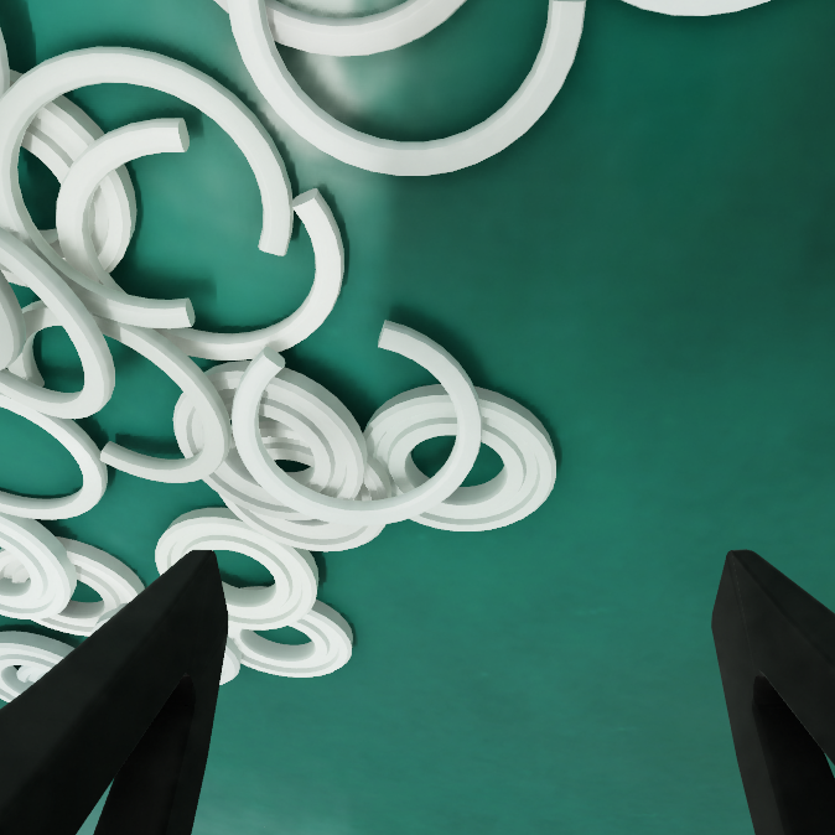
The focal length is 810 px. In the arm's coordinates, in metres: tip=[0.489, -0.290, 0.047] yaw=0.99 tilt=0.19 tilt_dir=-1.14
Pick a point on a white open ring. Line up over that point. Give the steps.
White open ring: at (264, 462)
Going straight down, the gripper lands at: (495, 321)
Error right in the image ≈ -0.044 m
Error up in the image ≈ -0.028 m
Image right, in the arm's axes = (cos(yaw), sin(yaw)) = (cos(0.99), sin(0.99)) = (0.549, 0.836)
Image up, in the arm's axes = (-sin(yaw), cos(yaw)) = (-0.836, 0.549)
Move = error right · image right + error up · image up = -0.044 · (0.549, 0.836) + (-0.028) · (-0.836, 0.549) = (-0.001, -0.052) m
New position = tip + move = (0.489, -0.290) + (-0.001, -0.052) = (0.488, -0.342) m
Length of the move = √((-0.001)² + (-0.052)²) = 0.052 m
Lined up before the move (within 0.02 m)? 0.052 ≥ 0.02, so no
